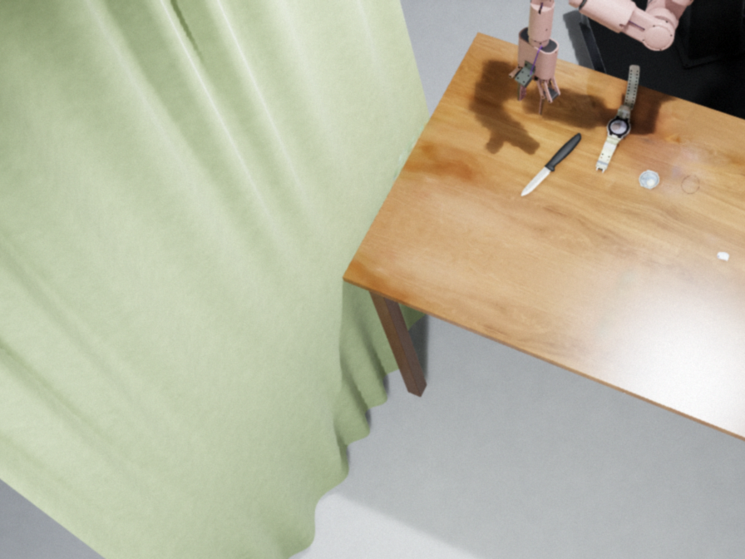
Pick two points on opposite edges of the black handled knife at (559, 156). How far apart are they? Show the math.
Actual span ≈ 18.9 cm
Opposite edges: (526, 194), (580, 133)
Span in the image = √((580 − 526)² + (194 − 133)²) = 81 px
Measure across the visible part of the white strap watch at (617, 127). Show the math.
Actual span ≈ 24.5 cm
Opposite edges: (601, 170), (639, 74)
Span in the image = √((639 − 601)² + (170 − 74)²) = 103 px
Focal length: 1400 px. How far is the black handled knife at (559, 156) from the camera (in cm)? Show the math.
Depth = focal length × actual span ÷ span in the image = 1400 × 18.9 ÷ 81 = 326.7 cm
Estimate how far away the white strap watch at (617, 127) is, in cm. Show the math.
Depth = focal length × actual span ÷ span in the image = 1400 × 24.5 ÷ 103 = 333.0 cm
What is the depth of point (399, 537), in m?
3.601
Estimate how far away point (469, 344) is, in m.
3.797
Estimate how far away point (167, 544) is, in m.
2.772
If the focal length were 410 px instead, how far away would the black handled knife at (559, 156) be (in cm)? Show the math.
Depth = focal length × actual span ÷ span in the image = 410 × 18.9 ÷ 81 = 95.7 cm
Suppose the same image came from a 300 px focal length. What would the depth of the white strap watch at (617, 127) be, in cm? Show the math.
Depth = focal length × actual span ÷ span in the image = 300 × 24.5 ÷ 103 = 71.4 cm
